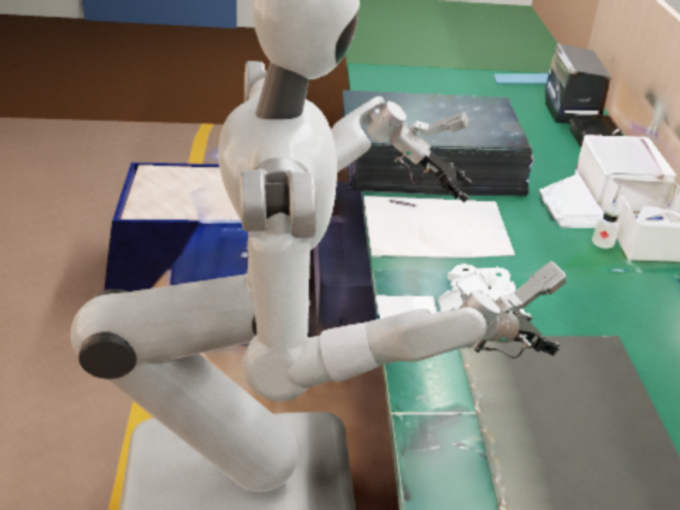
Operator: How far from the camera would you say the shut white cardboard box near 632,155 is, in metres? Leave out the unit.
Robot: 2.30
Operator: How far back from the lens is the white board near 456,228, in metres? Leave out the unit.
Robot: 2.16
Operator: Tell me the distance from the viewpoint to the black carton near 577,95. [metres] Leave out the unit.
Robot: 2.67
Operator: Determine whether the spot at pixel 315,169 or the open white cardboard box near 679,211 is closer to the camera.
Robot: spot at pixel 315,169
